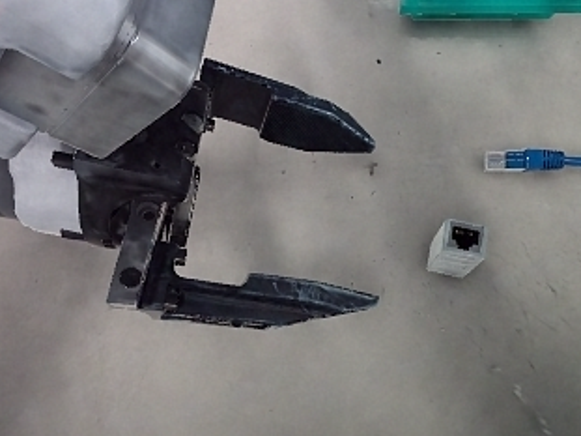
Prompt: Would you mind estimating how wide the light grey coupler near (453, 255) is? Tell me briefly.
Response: 2.8 centimeters or so.

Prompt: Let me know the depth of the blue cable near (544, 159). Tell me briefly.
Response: It's 21.0 centimeters away.

